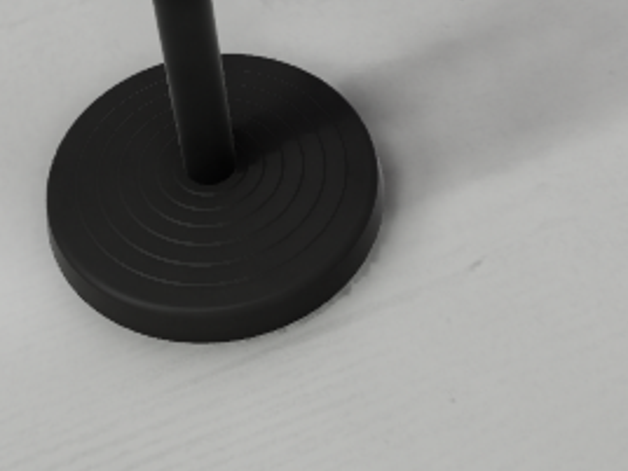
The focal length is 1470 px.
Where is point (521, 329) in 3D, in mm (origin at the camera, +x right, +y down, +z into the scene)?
(64, 29, 458)

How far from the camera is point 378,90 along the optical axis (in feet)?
1.695

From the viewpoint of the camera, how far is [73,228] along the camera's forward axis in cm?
46.9

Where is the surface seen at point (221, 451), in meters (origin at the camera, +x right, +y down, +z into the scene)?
(-0.027, 0.063, 0.439)

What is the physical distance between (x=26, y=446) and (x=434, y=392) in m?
0.122

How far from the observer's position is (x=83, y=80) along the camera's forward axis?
0.526 m

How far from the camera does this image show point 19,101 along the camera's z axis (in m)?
0.522

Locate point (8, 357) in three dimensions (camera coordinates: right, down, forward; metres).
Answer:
(-0.094, 0.037, 0.462)

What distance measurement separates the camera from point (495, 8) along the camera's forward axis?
53.7 centimetres

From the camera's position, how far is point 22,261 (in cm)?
48.2

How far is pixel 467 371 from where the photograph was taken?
0.450m

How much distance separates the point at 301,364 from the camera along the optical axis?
0.455m

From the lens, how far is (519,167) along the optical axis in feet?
1.620
